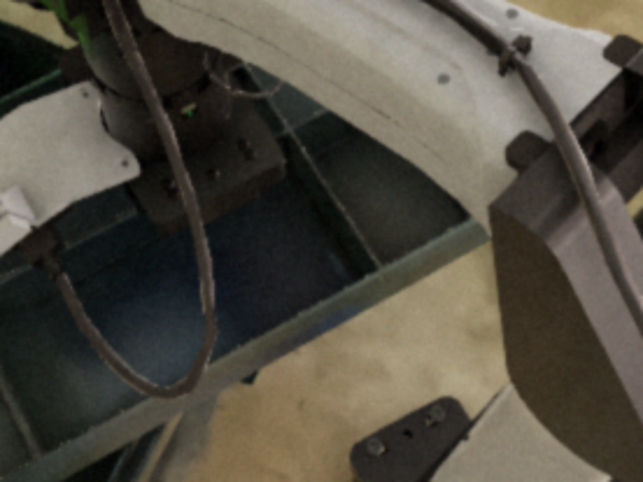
Q1. Depth reading at the spot at (509, 457)? In centimetres, please. Round it. Don't use digits.
A1. sixty-eight centimetres

Q2. Depth-wise, which is further back, the spot at (343, 47) or the spot at (166, 243)?
A2. the spot at (166, 243)

Q3. Looking at this photo, what's the depth of the spot at (474, 87)? In centimetres, please. Round it. Don't use digits.
A3. fifty-two centimetres

Q4. From the camera's point of view, which is nearer: the spot at (383, 126) or the spot at (47, 189)?
A4. the spot at (383, 126)

